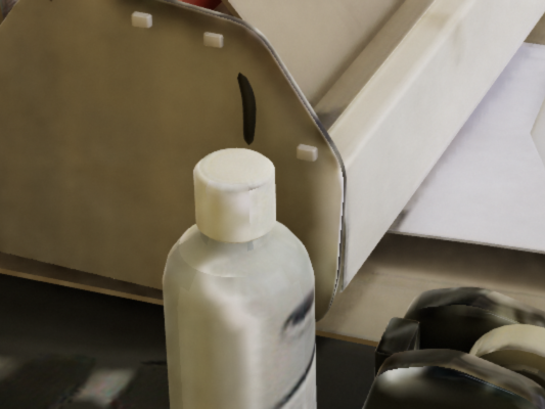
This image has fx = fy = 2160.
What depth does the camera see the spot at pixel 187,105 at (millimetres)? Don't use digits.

Six hundred forty-four millimetres.

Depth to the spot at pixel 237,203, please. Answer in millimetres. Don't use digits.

Five hundred sixty-four millimetres.

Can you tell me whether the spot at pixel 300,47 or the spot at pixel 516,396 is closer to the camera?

The spot at pixel 516,396.

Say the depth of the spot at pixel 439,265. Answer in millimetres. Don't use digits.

Seven hundred thirteen millimetres.

